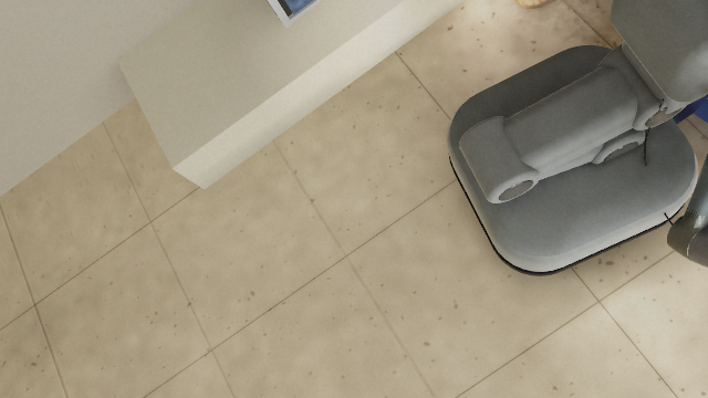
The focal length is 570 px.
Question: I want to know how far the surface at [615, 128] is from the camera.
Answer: 1.43 m

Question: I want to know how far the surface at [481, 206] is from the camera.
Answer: 1.67 m

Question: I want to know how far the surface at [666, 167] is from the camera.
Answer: 1.55 m

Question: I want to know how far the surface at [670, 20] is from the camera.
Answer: 1.13 m

